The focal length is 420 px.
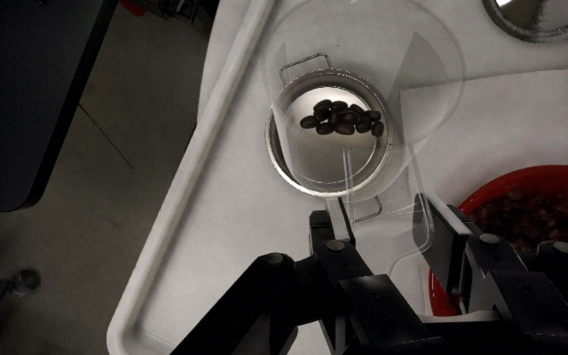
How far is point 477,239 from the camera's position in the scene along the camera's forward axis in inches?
4.89

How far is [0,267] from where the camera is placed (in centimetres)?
116.2

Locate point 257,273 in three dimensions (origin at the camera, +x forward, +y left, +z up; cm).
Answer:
(11.3, 0.7, -2.6)

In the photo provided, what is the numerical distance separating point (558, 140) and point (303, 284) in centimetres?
30.9

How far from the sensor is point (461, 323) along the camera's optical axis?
9.2cm

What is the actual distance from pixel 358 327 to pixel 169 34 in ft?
3.69

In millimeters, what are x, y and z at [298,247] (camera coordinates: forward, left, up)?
(357, -12, -59)

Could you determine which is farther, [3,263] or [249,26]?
[3,263]

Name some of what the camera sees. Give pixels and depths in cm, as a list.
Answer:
- clear measuring cup (339, 35): 20.9 cm
- coffee bean (350, 129): 24.3 cm

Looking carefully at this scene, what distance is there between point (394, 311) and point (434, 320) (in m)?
0.01

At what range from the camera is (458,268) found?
134mm

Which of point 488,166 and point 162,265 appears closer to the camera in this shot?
point 488,166

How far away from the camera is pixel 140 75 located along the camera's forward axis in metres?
1.10

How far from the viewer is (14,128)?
1.016 ft

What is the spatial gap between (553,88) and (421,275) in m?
0.18

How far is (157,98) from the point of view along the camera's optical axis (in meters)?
1.10

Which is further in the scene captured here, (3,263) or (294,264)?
(3,263)

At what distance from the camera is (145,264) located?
34.2 centimetres
